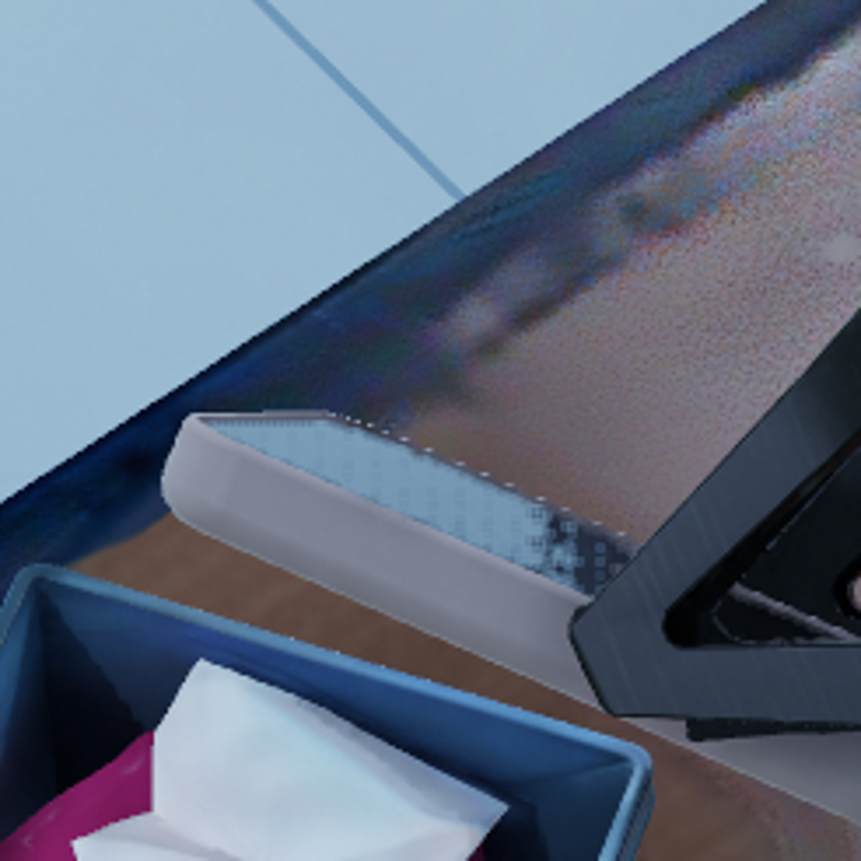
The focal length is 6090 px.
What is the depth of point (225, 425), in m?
0.665
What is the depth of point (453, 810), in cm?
107.9
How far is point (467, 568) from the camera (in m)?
0.640
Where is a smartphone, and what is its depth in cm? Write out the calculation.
Pixel: (341, 530)
Opposite edges: (178, 432), (577, 606)
Apparent span = sqrt((577 - 178)**2 + (606 - 432)**2) = 435 px
Actual span ~ 4.8 cm
Depth = focal length * actual span / apparent span = 6090 * 4.8 / 435 = 67.2 cm
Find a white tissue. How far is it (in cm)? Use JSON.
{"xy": [330, 834], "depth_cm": 107.5}
